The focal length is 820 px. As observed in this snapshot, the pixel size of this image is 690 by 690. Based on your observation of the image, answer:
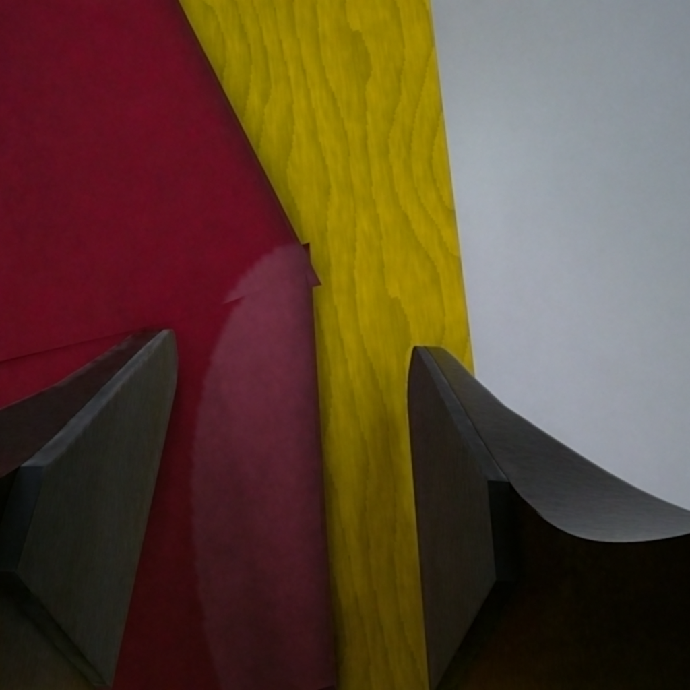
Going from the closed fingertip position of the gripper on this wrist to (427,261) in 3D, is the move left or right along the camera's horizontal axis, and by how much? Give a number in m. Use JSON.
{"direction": "right", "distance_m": 0.028}

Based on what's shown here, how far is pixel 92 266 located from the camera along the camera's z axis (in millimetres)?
171

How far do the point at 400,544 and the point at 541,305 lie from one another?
0.120 meters

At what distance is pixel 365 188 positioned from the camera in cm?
18.9

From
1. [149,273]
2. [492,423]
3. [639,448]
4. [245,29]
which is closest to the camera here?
[492,423]

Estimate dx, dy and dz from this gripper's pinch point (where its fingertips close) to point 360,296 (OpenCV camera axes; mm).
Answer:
(13, -8, 47)

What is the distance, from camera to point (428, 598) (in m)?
0.125

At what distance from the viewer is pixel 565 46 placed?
28.2cm

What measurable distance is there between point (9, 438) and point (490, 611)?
5.5 cm

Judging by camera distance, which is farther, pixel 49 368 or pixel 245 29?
pixel 245 29

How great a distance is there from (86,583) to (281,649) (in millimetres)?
80

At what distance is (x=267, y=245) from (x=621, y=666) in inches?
5.13

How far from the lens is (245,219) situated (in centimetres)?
17.3

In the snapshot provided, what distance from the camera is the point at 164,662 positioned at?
171 mm

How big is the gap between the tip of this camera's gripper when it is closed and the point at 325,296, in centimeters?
4.8

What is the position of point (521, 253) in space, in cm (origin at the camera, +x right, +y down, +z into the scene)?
(5.9, -3.1, 27.5)

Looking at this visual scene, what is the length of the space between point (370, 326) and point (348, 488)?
0.120 feet

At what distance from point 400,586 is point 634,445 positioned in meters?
0.122

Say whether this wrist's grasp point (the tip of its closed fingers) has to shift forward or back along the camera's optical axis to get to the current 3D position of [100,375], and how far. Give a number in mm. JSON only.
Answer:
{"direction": "back", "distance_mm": 27}

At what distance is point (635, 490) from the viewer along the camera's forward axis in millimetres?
82

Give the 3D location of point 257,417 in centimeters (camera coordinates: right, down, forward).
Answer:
(-1.8, 1.5, 17.2)

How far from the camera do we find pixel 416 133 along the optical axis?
0.190m

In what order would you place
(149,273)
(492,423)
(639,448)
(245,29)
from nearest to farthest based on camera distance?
(492,423) → (149,273) → (245,29) → (639,448)

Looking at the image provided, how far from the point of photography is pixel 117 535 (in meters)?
0.116

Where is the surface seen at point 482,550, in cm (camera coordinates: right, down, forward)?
(1.4, 2.1, 8.6)

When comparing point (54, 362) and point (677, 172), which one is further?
point (677, 172)

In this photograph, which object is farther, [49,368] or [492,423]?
[49,368]
